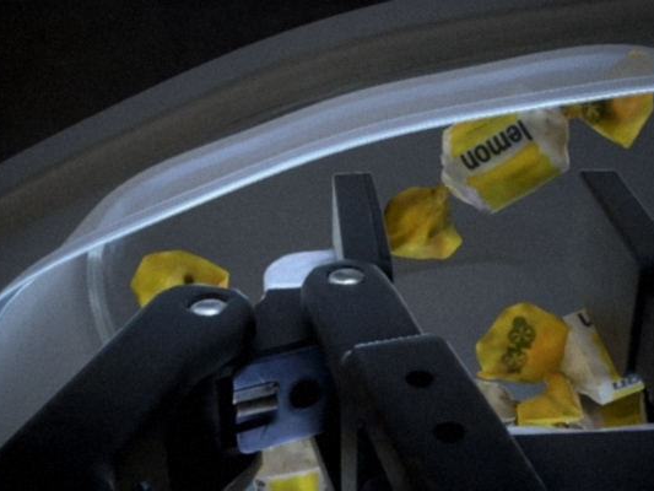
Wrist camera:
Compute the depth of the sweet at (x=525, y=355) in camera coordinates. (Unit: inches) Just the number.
7.1
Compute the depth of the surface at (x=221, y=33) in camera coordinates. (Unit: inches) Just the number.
6.2
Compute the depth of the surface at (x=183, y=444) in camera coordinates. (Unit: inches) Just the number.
4.9
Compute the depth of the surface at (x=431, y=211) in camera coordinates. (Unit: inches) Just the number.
6.5
